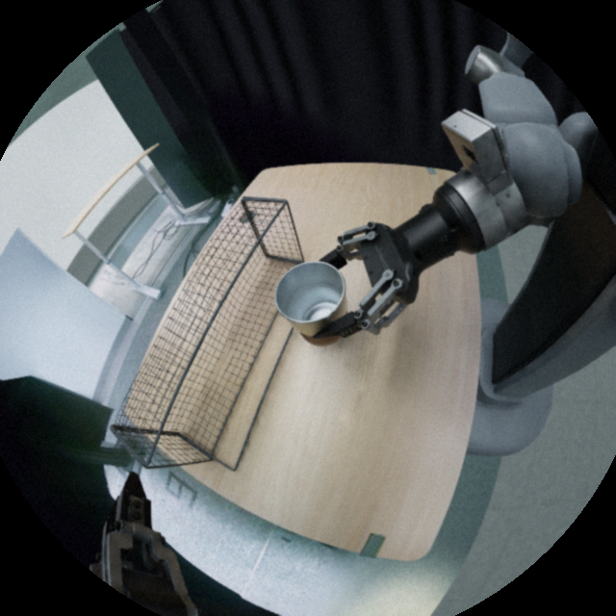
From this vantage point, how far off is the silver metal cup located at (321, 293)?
About 30.9 centimetres.
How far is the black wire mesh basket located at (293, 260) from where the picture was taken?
About 42.6 centimetres.
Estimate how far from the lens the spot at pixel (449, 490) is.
About 19.3 centimetres.
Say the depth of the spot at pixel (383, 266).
About 20.9 centimetres.
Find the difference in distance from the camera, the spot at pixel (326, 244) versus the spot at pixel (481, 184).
About 29.9 centimetres.
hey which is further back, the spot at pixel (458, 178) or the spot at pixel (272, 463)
The spot at pixel (272, 463).
